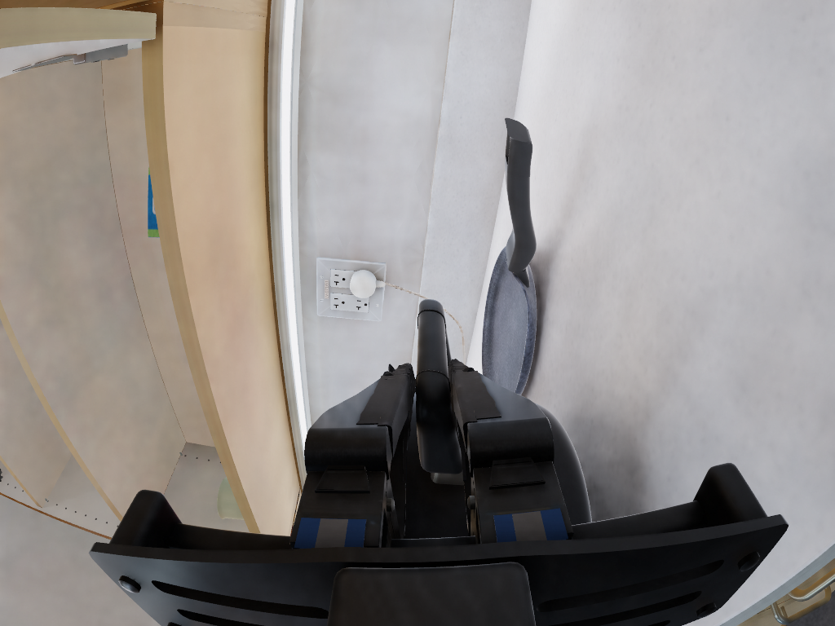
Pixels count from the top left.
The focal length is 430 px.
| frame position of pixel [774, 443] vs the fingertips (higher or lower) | lower |
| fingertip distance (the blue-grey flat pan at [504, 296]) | 38.8 centimeters |
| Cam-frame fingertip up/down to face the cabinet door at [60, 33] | up |
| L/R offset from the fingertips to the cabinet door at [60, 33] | left 18.4 centimeters |
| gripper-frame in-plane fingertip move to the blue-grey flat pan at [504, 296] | right 10.1 centimeters; down 12.9 centimeters |
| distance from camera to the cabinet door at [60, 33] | 13.1 centimeters |
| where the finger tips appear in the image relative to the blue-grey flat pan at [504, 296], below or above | below |
